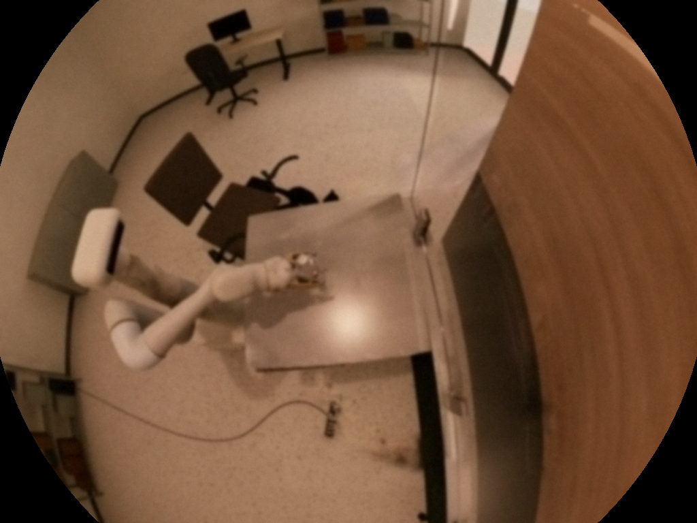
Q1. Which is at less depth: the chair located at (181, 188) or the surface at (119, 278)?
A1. The surface at (119, 278)

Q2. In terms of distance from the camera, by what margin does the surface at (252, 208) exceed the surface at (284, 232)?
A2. 19.4 inches

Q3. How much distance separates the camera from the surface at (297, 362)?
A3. 29.3 inches

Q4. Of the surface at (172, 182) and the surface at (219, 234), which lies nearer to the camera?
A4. The surface at (172, 182)

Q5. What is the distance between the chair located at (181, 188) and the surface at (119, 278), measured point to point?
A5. 31.6 inches

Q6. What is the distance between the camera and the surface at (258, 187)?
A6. 60.2 inches

